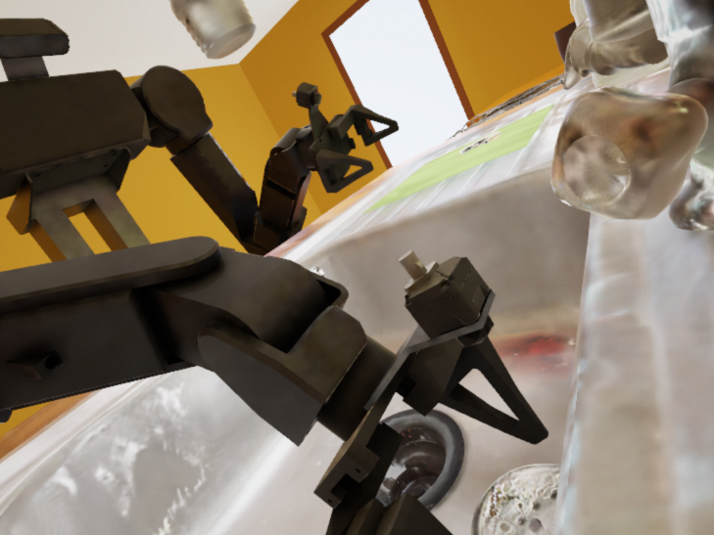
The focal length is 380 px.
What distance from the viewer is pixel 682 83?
114 millimetres

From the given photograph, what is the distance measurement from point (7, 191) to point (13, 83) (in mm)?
150

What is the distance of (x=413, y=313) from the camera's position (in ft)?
0.520

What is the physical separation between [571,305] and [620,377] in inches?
11.65

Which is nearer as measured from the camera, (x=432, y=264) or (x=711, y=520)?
(x=711, y=520)

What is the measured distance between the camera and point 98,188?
0.685 meters

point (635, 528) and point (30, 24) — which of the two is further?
point (30, 24)

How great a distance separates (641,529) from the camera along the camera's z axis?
0.235ft

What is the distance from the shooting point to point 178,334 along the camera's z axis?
0.775 feet

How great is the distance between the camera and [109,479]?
12.14 inches

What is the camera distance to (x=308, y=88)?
54.9 centimetres

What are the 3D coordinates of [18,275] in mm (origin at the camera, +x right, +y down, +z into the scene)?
(-206, 5, 228)

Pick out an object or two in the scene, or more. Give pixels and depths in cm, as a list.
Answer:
- green cloth (522,134): 51.6 cm
- tap knob (643,137): 9.2 cm

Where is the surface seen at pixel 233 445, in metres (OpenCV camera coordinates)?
(-0.128, 0.184, 0.389)

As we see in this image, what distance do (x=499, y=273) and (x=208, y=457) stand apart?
1.141 ft

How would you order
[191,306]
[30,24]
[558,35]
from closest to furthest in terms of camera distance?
[191,306] < [30,24] < [558,35]

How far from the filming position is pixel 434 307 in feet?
0.499

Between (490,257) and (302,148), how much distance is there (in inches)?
14.32
